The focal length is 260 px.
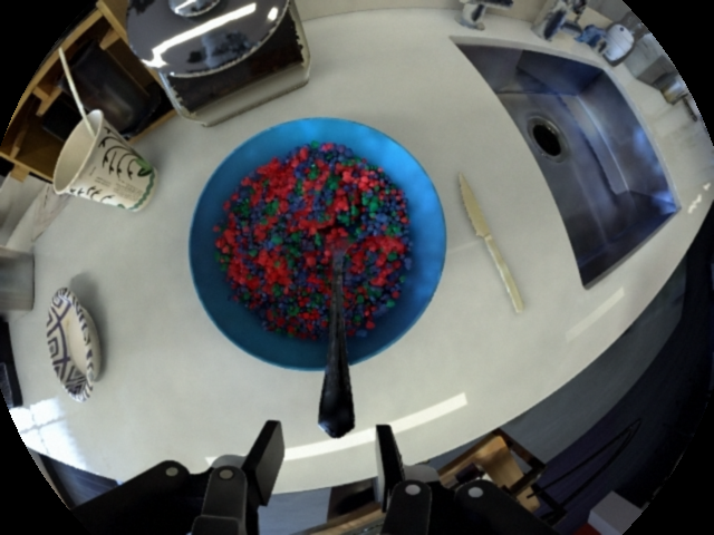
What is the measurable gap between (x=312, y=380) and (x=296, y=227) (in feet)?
0.426

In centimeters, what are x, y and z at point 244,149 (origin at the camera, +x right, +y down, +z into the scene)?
(-8.4, -8.8, 16.8)

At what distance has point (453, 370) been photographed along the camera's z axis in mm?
209

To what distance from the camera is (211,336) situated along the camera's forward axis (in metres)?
0.211

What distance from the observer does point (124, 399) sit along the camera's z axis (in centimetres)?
19.9

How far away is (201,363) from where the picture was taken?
20.8 centimetres

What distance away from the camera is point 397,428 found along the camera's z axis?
203 mm

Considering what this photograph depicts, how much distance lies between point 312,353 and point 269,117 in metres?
0.241

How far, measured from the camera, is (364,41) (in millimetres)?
255

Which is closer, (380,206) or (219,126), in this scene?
(380,206)

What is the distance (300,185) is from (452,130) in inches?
6.81

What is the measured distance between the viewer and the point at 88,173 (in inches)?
5.01

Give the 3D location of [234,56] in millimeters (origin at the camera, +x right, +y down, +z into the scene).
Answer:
(-89, -154, 130)

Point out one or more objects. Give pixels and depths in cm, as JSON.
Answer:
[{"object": "spoon", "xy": [336, 408], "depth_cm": 13.0}, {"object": "patterned paper cup", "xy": [98, 173], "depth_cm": 13.8}, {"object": "blue bowl", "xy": [396, 161], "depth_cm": 17.4}, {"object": "patterned dish", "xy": [68, 314], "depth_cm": 20.1}]

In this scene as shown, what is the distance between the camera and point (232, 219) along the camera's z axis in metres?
0.189

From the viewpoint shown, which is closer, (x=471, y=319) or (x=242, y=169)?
(x=242, y=169)

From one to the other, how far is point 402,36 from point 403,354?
15.86 inches

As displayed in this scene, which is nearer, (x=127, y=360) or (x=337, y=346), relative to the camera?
(x=337, y=346)
